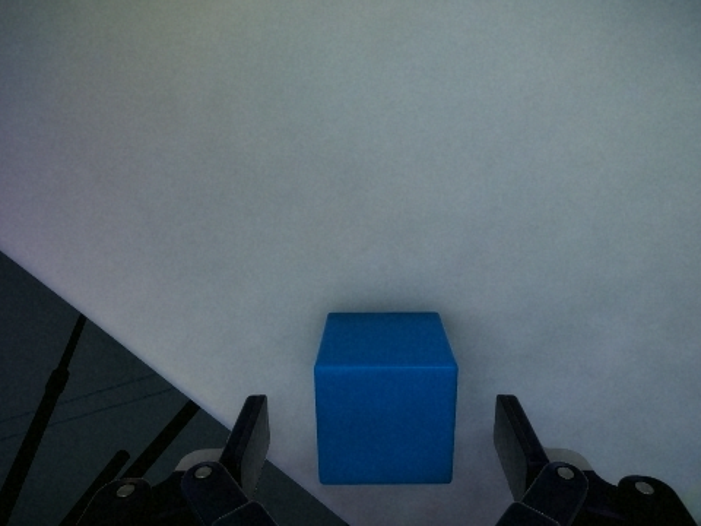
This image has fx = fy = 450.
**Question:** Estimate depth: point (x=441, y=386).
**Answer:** 15.4 centimetres

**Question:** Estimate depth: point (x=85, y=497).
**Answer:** 60.2 centimetres

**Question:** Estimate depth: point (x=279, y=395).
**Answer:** 21.6 centimetres

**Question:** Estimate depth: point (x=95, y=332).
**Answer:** 105.5 centimetres

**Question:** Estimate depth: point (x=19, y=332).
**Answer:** 106.5 centimetres

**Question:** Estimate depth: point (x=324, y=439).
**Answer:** 16.2 centimetres

